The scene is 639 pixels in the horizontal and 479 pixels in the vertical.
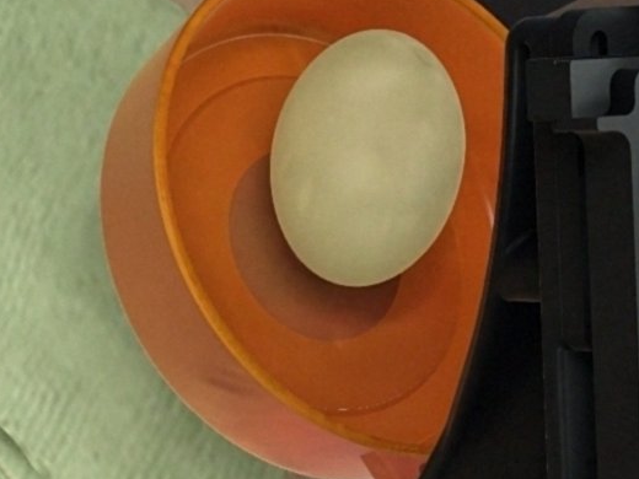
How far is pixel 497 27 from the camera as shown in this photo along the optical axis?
2.451ft

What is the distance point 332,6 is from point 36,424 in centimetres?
8.9

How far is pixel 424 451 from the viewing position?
70.9cm

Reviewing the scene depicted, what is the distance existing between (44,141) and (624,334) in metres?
0.18

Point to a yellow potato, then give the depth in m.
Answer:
(364, 150), 0.717 m

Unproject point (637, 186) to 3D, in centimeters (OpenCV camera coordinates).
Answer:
(4.5, -0.8, 61.3)

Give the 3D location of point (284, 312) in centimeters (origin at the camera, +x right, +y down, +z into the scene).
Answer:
(-0.6, 1.2, 73.2)

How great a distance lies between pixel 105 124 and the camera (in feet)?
2.55

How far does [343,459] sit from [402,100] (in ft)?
0.20

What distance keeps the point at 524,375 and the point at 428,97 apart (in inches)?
2.82

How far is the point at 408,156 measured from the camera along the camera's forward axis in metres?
0.72

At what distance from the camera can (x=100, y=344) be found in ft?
2.50

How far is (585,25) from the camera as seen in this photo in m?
0.63

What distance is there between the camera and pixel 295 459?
2.351ft

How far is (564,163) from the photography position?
0.63m
